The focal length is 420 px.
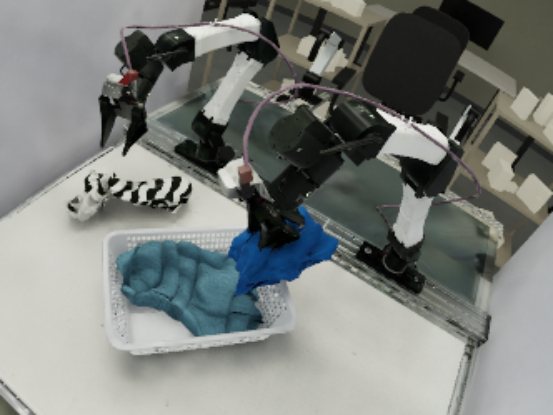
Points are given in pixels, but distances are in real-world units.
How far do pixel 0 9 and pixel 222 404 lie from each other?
2.922ft

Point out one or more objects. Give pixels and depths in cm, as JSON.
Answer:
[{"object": "white plastic basket", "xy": [135, 327], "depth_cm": 77.4}]

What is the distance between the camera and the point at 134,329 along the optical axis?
0.771m

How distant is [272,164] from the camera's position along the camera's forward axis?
1272 millimetres

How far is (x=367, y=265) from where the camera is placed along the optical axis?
3.495 ft

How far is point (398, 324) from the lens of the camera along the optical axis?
942mm

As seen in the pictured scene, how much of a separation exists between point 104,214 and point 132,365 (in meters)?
0.405

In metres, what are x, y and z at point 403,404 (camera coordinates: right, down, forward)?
(0.264, 0.413, 0.781)

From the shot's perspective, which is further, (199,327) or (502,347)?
(502,347)

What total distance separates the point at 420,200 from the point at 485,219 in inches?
30.35

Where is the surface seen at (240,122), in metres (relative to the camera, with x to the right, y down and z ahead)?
(-0.124, -0.288, 1.403)

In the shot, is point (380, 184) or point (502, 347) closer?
point (502, 347)

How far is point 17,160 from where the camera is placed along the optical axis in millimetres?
911

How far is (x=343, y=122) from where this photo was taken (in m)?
0.589

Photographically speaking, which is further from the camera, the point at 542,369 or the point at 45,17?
the point at 45,17

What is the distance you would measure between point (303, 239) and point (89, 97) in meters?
0.751

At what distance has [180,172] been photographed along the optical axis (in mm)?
1148

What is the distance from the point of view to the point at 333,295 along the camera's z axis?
95.9 cm
